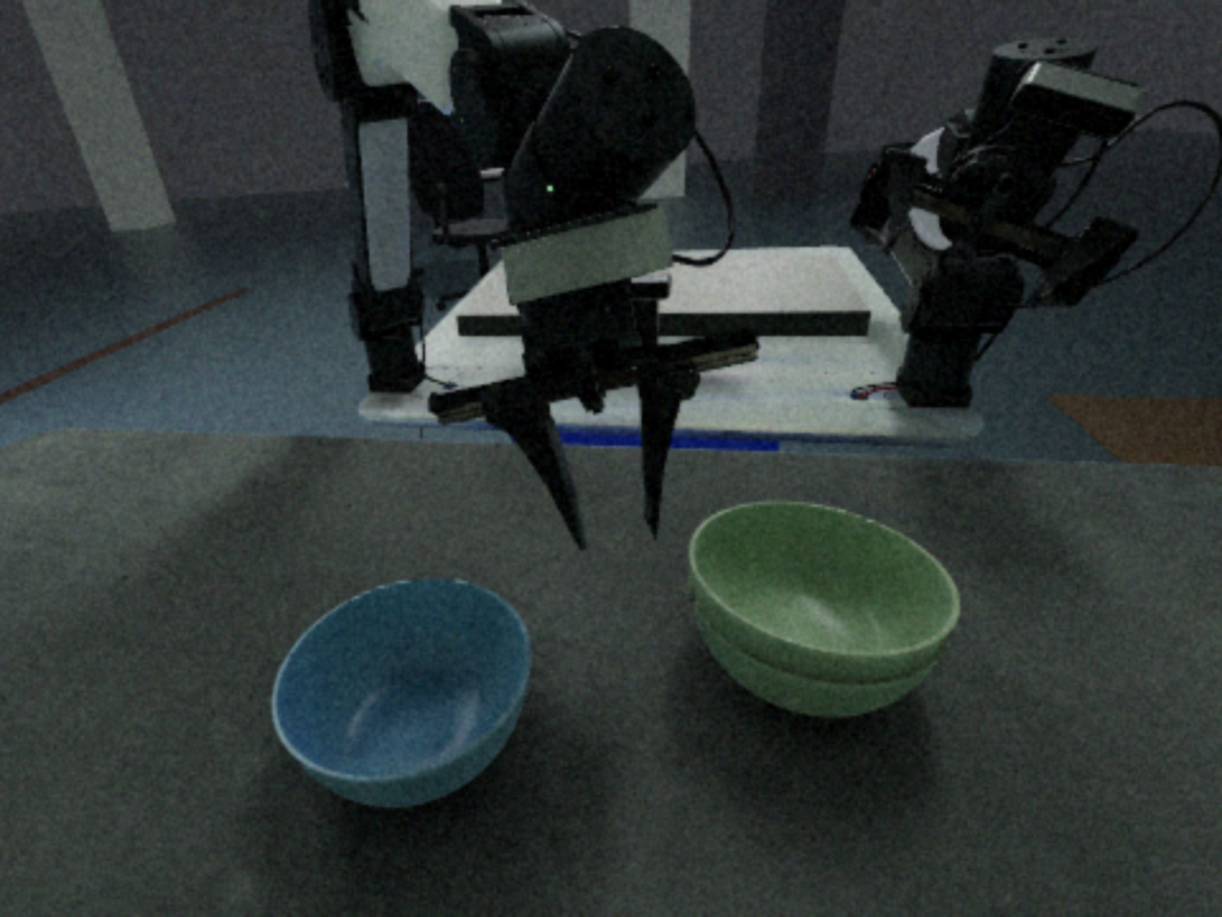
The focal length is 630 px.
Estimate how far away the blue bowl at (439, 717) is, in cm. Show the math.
Physical size ≈ 13.3 cm
Edge pixels: (315, 779), (498, 596)
Apparent size = √((498 − 315)² + (779 − 596)²) = 259 px
Depth = focal length × physical size / apparent size = 630 × 13.3 / 259 = 32.4 cm
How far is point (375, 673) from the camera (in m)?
0.378
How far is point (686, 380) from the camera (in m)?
0.289
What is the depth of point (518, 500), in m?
0.553
